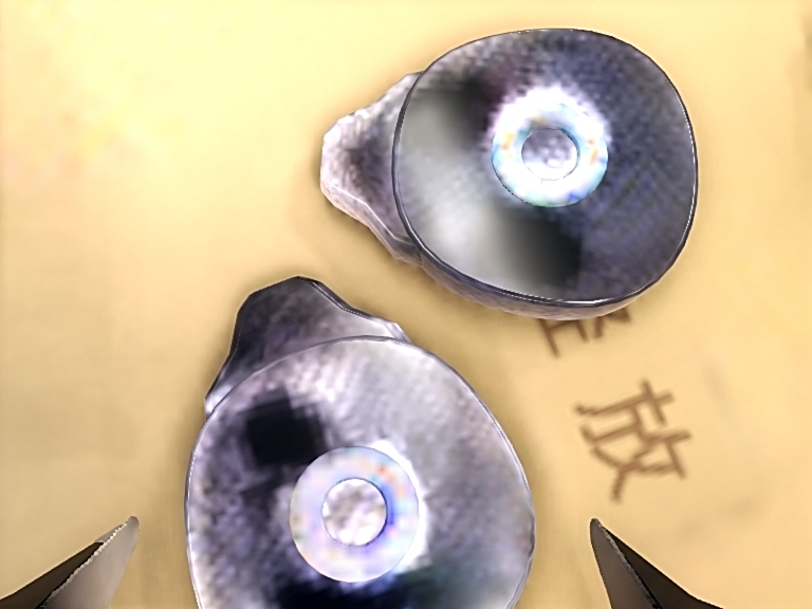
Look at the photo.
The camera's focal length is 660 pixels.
> whats the distance gripper tips -> point [186, 227]
Measure in m.
0.082 m
> If I wanted my jaws lined up with point [67, 493], how far would I slide sideways? Measure in m.
Left 0.068 m
> does the tool need to go right to center on point [526, 19]
Yes
> Quick check: fingertips to point [67, 493], along the approach axis, how far? Measure in m.
0.015 m
> In the end effector frame, what up/down move lines me up with point [526, 19]? Measure in m.
Up 0.100 m
